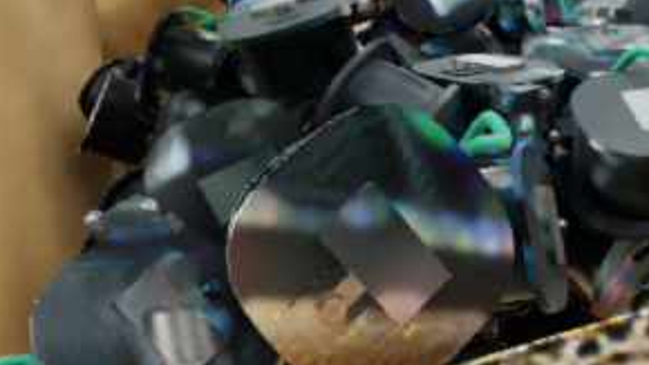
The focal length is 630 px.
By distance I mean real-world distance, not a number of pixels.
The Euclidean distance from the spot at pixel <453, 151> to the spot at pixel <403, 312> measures 2.2 centimetres.
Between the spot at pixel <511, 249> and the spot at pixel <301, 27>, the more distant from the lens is the spot at pixel <301, 27>.
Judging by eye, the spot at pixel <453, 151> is 8.4 centimetres from the camera.
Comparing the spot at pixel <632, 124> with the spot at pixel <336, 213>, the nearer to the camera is the spot at pixel <336, 213>.
